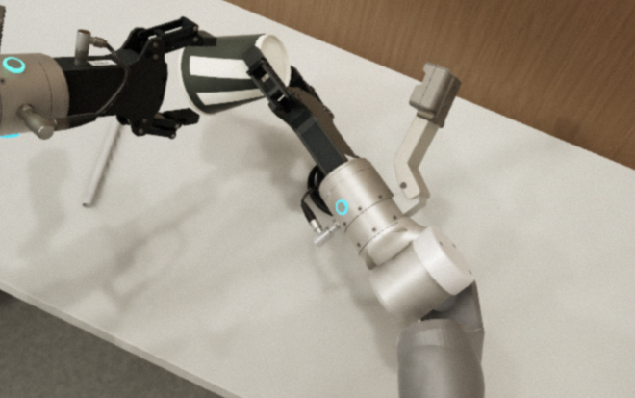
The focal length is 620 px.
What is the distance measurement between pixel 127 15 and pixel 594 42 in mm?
617

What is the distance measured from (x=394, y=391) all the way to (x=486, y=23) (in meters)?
0.457

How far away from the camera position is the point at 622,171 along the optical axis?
82.5 centimetres

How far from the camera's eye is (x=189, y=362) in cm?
60.9

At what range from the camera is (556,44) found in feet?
2.443

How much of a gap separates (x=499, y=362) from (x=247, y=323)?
264 mm

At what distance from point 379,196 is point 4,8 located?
360 mm

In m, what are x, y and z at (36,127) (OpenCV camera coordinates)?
(-0.186, -0.048, 0.425)

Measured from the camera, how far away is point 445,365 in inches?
18.11

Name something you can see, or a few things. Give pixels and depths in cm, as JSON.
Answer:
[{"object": "white straw", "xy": [106, 155], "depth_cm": 72.5}]

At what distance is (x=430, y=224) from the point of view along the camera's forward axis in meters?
0.736

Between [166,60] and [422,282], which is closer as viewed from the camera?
[422,282]

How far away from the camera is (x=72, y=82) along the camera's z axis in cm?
47.8

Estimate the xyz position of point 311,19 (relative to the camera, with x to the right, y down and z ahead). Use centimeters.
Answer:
(-0.8, -25.5, 88.1)

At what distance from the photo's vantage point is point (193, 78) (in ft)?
2.083

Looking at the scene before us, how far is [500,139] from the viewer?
830 millimetres

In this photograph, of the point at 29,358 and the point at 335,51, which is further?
the point at 29,358
